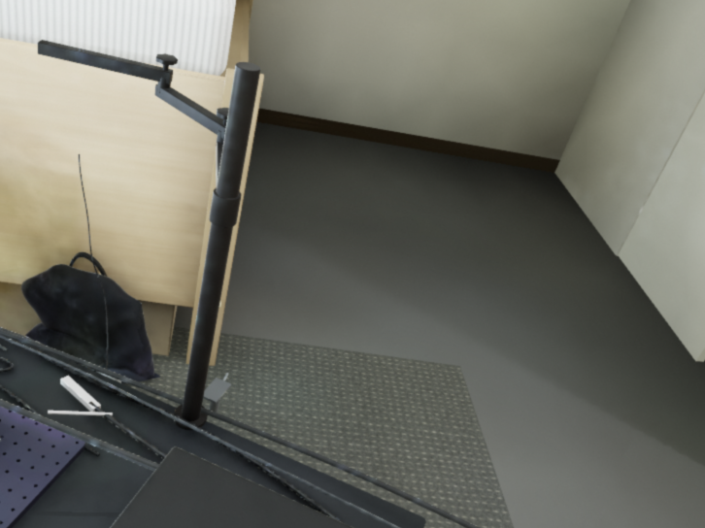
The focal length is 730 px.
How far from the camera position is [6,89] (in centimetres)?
188.1

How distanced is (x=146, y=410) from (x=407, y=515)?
1.534ft

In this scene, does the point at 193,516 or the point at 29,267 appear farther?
the point at 29,267

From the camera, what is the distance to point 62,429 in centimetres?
101.2

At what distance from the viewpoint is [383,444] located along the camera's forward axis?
2.335 m

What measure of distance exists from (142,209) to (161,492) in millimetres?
1293

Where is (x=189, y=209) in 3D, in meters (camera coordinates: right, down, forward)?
(-0.480, -0.160, 2.129)

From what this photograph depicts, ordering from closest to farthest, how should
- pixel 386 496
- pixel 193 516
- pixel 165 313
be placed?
pixel 193 516, pixel 386 496, pixel 165 313

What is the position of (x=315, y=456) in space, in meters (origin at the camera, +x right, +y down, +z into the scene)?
(-0.062, 0.317, 1.184)

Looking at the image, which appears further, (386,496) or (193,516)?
(386,496)

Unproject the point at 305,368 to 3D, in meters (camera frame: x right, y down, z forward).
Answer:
(-0.169, 0.369, 2.560)

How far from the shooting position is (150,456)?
1.124m

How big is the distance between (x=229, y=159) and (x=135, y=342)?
1.389 metres

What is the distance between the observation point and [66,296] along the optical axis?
2081 millimetres

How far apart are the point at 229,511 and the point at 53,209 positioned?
4.620ft

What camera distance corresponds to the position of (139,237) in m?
2.158

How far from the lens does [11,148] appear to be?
1.965m

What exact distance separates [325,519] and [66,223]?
145.3 cm

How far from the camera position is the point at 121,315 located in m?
2.145

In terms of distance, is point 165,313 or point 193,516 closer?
point 193,516

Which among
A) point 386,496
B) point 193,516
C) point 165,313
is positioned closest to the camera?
point 193,516

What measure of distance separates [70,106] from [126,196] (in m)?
0.294

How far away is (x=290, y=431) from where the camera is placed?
2.276 meters
